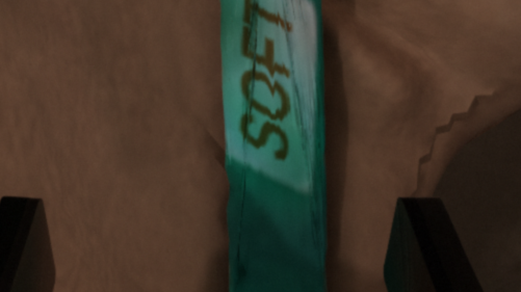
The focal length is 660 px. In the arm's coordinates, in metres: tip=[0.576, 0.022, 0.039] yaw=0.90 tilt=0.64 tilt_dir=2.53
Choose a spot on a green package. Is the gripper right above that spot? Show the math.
Green package: at (260, 201)
Where the gripper would land: (226, 168)
Offset right in the picture ≈ 0.009 m
Offset up in the picture ≈ -0.007 m
Picture right, in the arm's axes = (cos(yaw), sin(yaw)) = (cos(0.90), sin(0.90)) = (0.622, 0.783)
Picture up, in the arm's axes = (-sin(yaw), cos(yaw)) = (-0.783, 0.622)
Move = offset right * picture right + offset up * picture up = 0.009 * (0.622, 0.783) + (-0.007) * (-0.783, 0.622) = (0.011, 0.003) m
Target = tip + move = (0.576, 0.022) + (0.011, 0.003) = (0.587, 0.025) m
Length of the move = sqrt(0.011^2 + 0.003^2) = 0.011 m
Lined up (within 0.02 m)? 0.011 < 0.02, so yes
